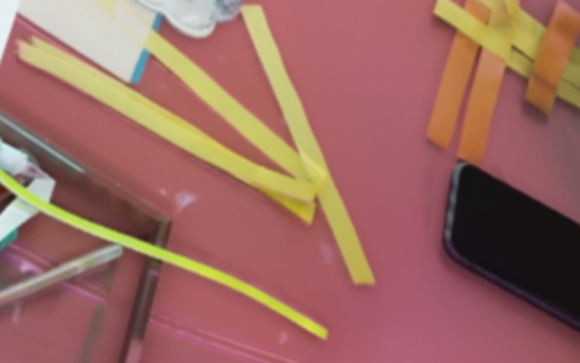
The direct distance between the yellow paper strip located at 232,107 and the brown tray located at 128,360 works out to 27 cm.
The z-distance from the camera to the yellow paper strip located at 232,107 is 334 cm.
From where the picture was taken, the orange paper strip located at 545,92 is about 352 cm away.
The distance separating the orange paper strip located at 545,92 and the spot at pixel 92,259 is roughly 46 cm.
The camera sees the spot at pixel 92,259 at a depth of 318 cm.
The estimated depth of the spot at pixel 538,101 from the camera is 351 cm.
